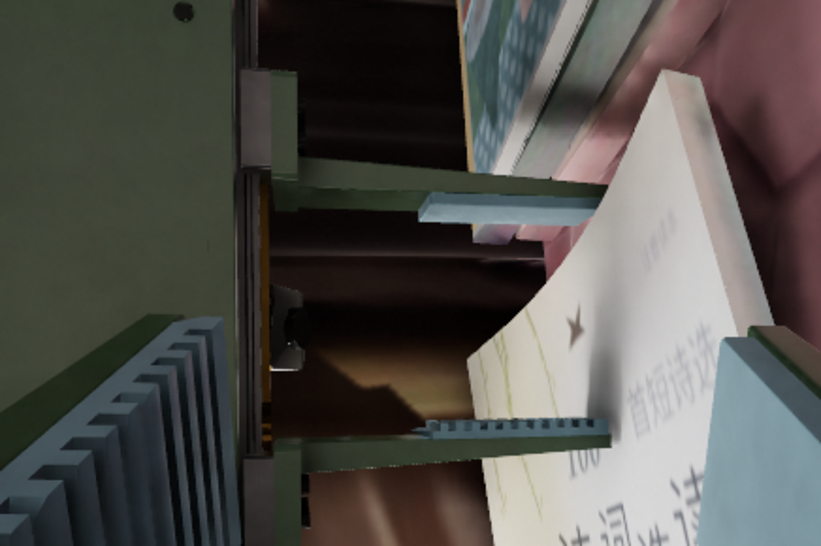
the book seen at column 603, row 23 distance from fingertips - 0.147 meters
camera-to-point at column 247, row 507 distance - 0.198 meters
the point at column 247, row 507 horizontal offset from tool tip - Left by 0.051 meters
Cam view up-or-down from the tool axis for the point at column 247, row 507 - Down
